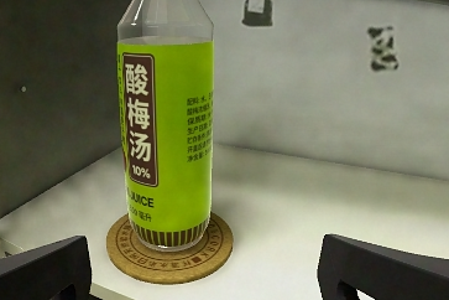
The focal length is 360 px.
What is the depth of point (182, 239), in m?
0.245
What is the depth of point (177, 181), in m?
0.227
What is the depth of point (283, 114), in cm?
42.9
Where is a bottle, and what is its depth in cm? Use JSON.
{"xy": [161, 86], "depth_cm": 20.4}
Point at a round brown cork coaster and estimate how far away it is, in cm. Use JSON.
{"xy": [147, 269], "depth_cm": 23.5}
